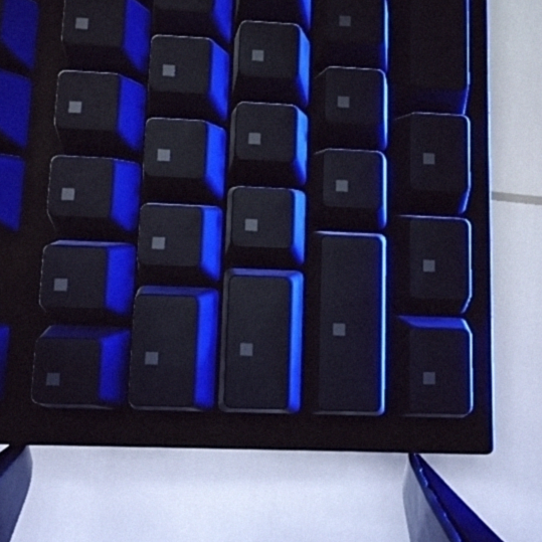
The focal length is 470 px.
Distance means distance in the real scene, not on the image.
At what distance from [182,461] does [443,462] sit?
0.076 metres

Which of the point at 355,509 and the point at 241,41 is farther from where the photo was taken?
the point at 355,509

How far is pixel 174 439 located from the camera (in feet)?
0.330

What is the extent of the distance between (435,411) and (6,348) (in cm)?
9.2

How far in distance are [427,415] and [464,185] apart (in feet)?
0.166

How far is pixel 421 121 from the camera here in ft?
0.337

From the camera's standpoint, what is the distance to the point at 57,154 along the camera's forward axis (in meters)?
0.106

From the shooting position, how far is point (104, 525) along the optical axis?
13.7cm

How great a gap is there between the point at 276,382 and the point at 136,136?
62 millimetres

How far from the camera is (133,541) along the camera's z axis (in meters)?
0.136

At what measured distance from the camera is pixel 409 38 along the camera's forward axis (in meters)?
0.105

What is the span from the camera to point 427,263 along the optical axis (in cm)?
9.9

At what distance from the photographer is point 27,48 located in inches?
4.19

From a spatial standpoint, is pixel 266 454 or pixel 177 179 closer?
pixel 177 179

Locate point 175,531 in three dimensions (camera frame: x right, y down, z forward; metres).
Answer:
(-0.028, 0.076, 0.135)

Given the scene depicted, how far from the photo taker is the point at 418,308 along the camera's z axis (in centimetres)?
10.4

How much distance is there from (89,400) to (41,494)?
71 millimetres

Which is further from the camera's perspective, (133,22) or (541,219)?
(541,219)

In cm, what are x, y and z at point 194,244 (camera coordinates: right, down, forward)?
(-1.6, -0.5, 9.7)

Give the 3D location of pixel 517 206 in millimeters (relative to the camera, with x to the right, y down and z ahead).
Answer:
(73, -19, 139)

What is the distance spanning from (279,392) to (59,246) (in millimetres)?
54
